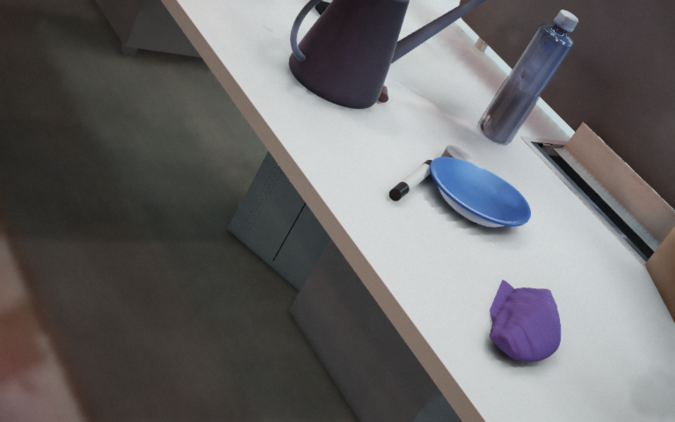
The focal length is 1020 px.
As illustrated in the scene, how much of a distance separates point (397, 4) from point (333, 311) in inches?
36.62

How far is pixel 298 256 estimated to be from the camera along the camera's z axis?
238.0cm

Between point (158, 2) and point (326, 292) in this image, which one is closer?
point (326, 292)

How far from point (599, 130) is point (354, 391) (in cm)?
76.9

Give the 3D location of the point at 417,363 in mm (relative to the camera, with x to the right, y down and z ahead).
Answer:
(157, 300, 2012)

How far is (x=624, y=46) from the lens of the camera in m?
1.730

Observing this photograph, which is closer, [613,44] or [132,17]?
[613,44]

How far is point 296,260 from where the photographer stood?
238.6 cm

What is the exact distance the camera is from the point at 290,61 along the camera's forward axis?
150.2 cm

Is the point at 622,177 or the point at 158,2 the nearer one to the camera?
the point at 622,177

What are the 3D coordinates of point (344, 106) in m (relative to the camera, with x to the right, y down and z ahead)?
(0.010, -0.151, 1.486)

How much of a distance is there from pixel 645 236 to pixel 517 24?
50.1 centimetres

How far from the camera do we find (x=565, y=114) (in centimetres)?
182.0

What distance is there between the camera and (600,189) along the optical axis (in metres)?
1.710

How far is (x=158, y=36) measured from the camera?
2906mm

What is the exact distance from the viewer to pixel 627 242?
5.171 feet

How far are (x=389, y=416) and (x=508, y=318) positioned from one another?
36.56 inches
